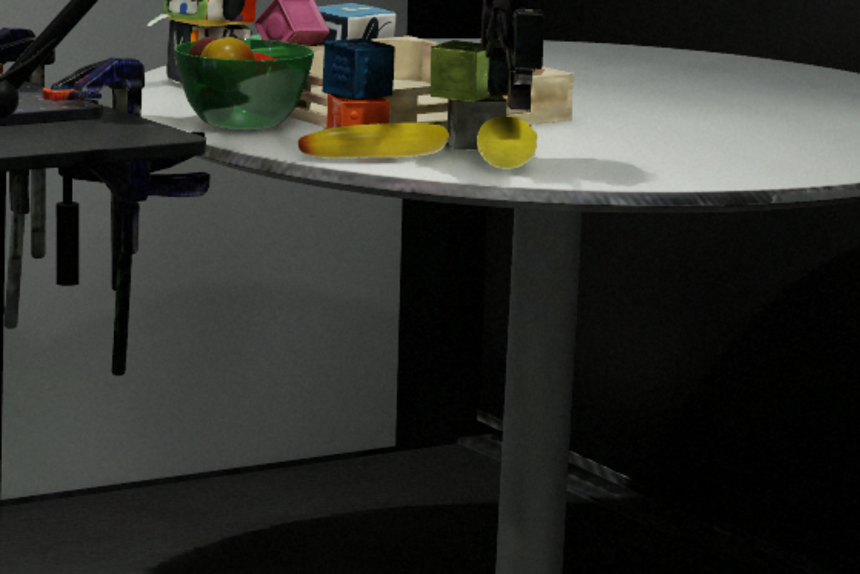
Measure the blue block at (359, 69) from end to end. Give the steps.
True size ≈ 7.5 cm
Endpoints: (323, 67), (393, 71)
Size in the image = √((393 − 323)² + (71 − 67)²) = 70 px
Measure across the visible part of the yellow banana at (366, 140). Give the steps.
True size ≈ 16.3 cm
Endpoints: (298, 142), (447, 138)
Size in the image = √((447 − 298)² + (142 − 138)²) = 149 px
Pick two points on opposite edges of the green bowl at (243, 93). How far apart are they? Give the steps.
True size ≈ 13.1 cm
Endpoints: (183, 83), (304, 83)
Size in the image = 304 − 183 = 121 px
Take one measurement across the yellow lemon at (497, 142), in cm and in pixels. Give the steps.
True size ≈ 6.1 cm
Endpoints: (476, 142), (536, 142)
Size in the image = 536 − 476 = 60 px
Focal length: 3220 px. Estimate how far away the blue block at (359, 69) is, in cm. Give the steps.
Depth = focal length × true size / size in the image = 3220 × 7.5 / 70 = 345.0 cm
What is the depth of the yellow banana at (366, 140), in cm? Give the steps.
Depth = focal length × true size / size in the image = 3220 × 16.3 / 149 = 352.3 cm
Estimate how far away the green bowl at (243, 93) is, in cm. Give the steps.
Depth = focal length × true size / size in the image = 3220 × 13.1 / 121 = 348.6 cm
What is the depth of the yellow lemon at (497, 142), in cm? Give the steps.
Depth = focal length × true size / size in the image = 3220 × 6.1 / 60 = 327.4 cm
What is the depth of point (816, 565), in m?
4.334
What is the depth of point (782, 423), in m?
4.382
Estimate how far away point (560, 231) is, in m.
3.705
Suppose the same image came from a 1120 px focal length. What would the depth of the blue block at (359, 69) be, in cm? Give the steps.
Depth = focal length × true size / size in the image = 1120 × 7.5 / 70 = 120.0 cm
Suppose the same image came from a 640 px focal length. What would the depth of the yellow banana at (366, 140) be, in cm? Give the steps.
Depth = focal length × true size / size in the image = 640 × 16.3 / 149 = 70.0 cm
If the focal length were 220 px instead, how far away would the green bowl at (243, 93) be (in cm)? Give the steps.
Depth = focal length × true size / size in the image = 220 × 13.1 / 121 = 23.8 cm
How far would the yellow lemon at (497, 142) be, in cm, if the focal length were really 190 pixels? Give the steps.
Depth = focal length × true size / size in the image = 190 × 6.1 / 60 = 19.3 cm
